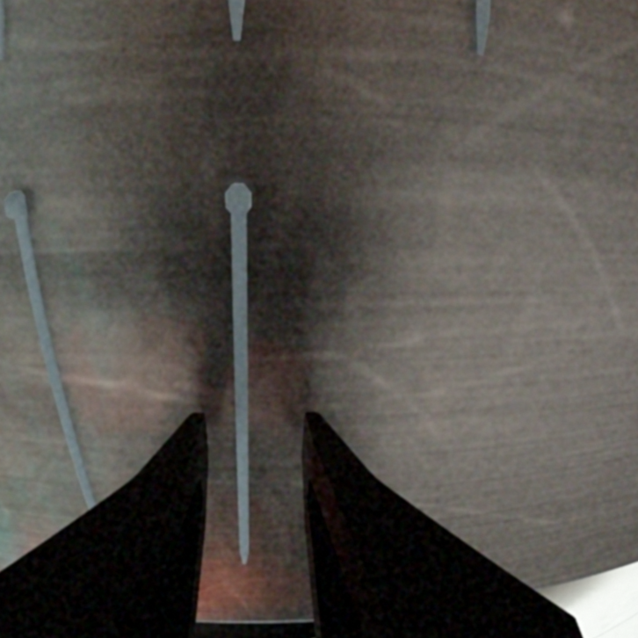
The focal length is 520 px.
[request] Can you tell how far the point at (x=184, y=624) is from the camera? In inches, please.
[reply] It's about 3.2 inches away.
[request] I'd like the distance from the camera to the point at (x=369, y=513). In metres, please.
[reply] That's 0.067 metres.
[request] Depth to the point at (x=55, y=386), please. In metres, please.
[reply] 0.105 metres from the camera.
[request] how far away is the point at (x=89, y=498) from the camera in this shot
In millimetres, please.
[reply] Maybe 125 millimetres.
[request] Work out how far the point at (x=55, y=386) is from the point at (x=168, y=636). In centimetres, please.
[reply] About 5.9 centimetres, straight-line.
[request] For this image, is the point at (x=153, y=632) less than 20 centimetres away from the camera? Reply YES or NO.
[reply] YES
